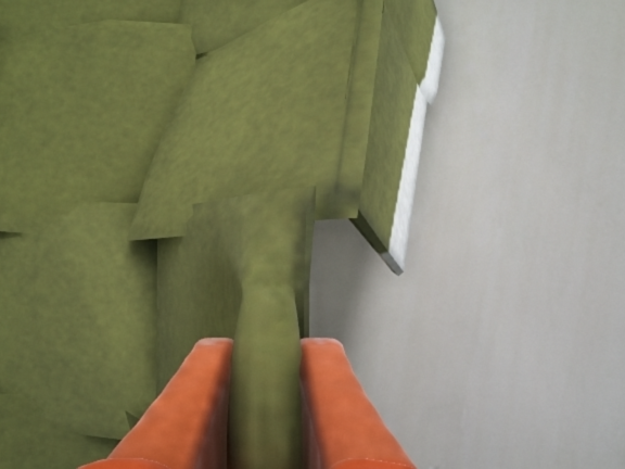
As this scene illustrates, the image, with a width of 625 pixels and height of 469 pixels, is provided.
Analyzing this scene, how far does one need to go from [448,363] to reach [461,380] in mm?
10

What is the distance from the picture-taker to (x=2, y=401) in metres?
0.155

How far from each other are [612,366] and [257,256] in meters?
0.214

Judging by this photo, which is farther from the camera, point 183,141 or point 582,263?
point 582,263

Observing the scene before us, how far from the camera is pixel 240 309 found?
0.078 m

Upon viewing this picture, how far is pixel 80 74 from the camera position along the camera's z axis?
0.161 metres

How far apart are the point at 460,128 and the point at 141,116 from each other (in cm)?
14.0

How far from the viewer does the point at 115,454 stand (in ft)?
0.151

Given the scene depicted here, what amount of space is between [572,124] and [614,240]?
0.197 feet

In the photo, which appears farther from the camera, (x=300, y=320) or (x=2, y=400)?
(x=2, y=400)

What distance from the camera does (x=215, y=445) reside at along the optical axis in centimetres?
6.1

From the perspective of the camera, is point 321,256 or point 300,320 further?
point 321,256

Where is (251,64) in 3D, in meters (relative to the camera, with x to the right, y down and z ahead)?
(-0.021, -0.058, 0.148)

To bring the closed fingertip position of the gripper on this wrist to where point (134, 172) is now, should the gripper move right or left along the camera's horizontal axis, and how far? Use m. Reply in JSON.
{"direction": "left", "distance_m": 0.058}

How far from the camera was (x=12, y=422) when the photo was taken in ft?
0.507

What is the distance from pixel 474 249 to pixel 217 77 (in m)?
0.136

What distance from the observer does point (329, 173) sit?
0.110 meters

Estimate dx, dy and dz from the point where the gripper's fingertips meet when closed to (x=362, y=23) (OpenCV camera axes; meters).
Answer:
(0.023, -0.090, 0.044)

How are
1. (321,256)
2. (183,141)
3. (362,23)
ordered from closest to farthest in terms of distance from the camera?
(362,23)
(183,141)
(321,256)

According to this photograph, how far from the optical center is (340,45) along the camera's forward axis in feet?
0.426

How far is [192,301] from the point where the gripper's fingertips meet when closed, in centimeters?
5.3

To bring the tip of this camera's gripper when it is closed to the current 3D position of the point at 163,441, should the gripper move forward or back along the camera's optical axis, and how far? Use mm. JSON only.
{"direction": "back", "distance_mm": 37}

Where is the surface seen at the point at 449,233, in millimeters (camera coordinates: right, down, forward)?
(62, 0, 206)

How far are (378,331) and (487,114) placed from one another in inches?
4.42

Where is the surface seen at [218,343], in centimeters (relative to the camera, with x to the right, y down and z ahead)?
(-1.7, 2.0, 7.8)

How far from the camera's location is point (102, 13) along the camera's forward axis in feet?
0.545

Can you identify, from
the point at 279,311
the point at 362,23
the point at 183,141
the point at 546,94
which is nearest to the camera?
the point at 279,311
